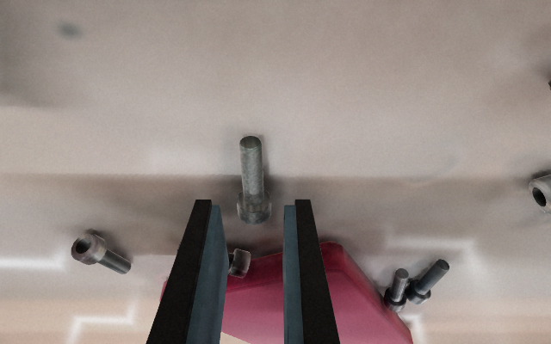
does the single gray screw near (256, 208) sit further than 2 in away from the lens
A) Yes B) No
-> A)
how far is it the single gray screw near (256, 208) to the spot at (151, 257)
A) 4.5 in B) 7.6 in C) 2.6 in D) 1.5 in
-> C)
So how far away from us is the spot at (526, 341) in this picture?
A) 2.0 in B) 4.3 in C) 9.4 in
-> C)
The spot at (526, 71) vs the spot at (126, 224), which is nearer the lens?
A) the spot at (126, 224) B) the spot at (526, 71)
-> B)
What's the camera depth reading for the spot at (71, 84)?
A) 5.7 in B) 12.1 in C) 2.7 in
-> C)
